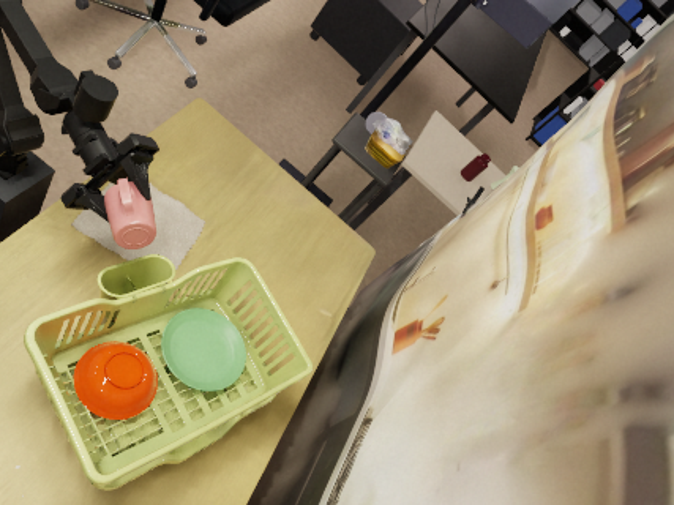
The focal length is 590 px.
- i need the depth for the spot at pixel (201, 496)
Measure in inches. A rough figure will do. Number only.
= 44
- Is the pink cup located at (138, 234) less than 20 in from the camera? True or false?
= false
- In the actual world, the light green dish rack located at (139, 444) is how far from the light green cutlery holder located at (150, 264)? Measure in inches. A rough figure will do. Number only.
= 13
- Find the distance between the pink cup located at (138, 234) and the red bowl located at (114, 389). Measure in inches. A rough figure will do. Number only.
= 11
